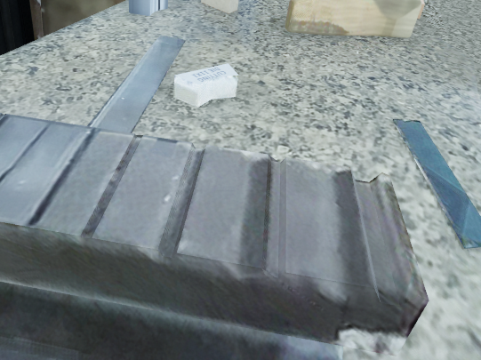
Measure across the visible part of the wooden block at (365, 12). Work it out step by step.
Real size ~ 14.0 cm
Opposite edges: (288, 10), (418, 14)
Size in the image = sqrt((418 - 288)**2 + (14 - 10)**2) = 130 px
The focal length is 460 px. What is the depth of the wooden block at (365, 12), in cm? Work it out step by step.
Distance = focal length * real size / size in the image = 460 * 14.0 / 130 = 49.5 cm
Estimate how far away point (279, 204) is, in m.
0.15
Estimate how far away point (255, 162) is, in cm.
16.0
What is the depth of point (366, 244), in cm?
13.3
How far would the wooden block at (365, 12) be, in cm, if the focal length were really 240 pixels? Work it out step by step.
Distance = focal length * real size / size in the image = 240 * 14.0 / 130 = 25.8 cm
